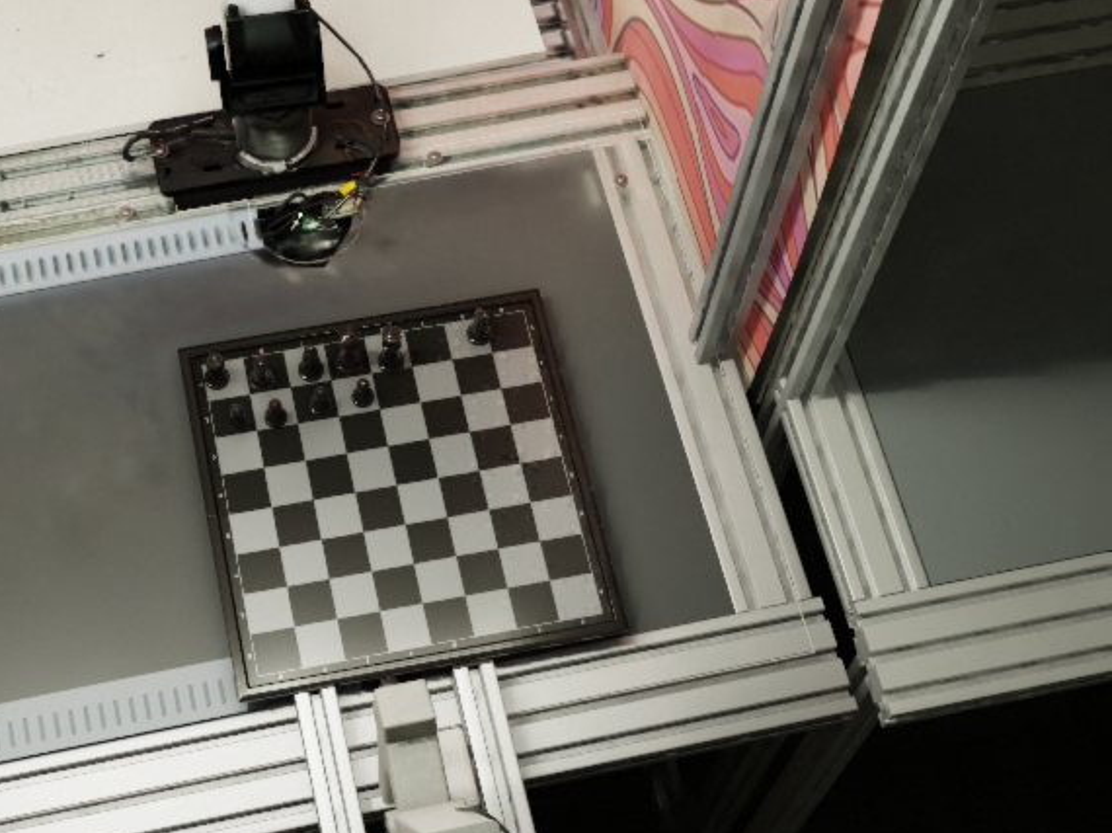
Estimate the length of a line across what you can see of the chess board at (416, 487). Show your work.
True span ≈ 28.8 cm
Endpoints: (208, 526), (585, 457)
Span in the image = sqrt((585 - 208)^2 + (526 - 457)^2) = 383 px
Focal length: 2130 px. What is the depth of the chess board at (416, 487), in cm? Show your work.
Distance from the camera = focal length * true span / span in the image = 2130 * 28.8 / 383 = 160.2 cm
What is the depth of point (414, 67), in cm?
179.4
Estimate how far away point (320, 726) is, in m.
1.51
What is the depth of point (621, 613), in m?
1.55
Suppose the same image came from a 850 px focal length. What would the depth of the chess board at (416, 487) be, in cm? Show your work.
Distance from the camera = focal length * true span / span in the image = 850 * 28.8 / 383 = 63.9 cm
